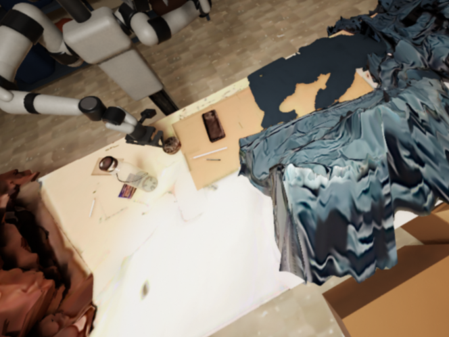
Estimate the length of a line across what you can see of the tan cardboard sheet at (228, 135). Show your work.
True size ≈ 40.0 cm
Opposite edges: (184, 157), (262, 119)
Size in pixels = sqrt((262 - 184)^2 + (157 - 119)^2) = 87 px
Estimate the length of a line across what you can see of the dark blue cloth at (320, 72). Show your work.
True size ≈ 68.8 cm
Opposite edges: (257, 105), (384, 41)
Size in pixels = sqrt((384 - 257)^2 + (105 - 41)^2) = 142 px
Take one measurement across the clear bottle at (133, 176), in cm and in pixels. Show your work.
True size ≈ 7.2 cm
Opposite edges: (130, 185), (138, 167)
Size in pixels = sqrt((138 - 130)^2 + (185 - 167)^2) = 20 px
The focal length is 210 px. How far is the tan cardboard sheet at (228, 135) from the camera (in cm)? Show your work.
Distance from the camera = focal length * true size / size in pixels = 210 * 40.0 / 87 = 96.6 cm
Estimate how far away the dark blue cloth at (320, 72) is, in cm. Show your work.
Distance from the camera = focal length * true size / size in pixels = 210 * 68.8 / 142 = 101.7 cm
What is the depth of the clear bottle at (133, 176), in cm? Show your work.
Distance from the camera = focal length * true size / size in pixels = 210 * 7.2 / 20 = 75.6 cm
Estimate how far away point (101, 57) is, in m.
0.85
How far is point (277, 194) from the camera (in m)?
0.77
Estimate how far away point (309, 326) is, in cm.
136.7
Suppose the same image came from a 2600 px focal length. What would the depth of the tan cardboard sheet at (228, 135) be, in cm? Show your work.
Distance from the camera = focal length * true size / size in pixels = 2600 * 40.0 / 87 = 1195.4 cm
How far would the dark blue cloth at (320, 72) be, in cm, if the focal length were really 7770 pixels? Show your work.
Distance from the camera = focal length * true size / size in pixels = 7770 * 68.8 / 142 = 3764.6 cm
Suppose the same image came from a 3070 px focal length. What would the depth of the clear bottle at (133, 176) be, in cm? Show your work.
Distance from the camera = focal length * true size / size in pixels = 3070 * 7.2 / 20 = 1105.2 cm
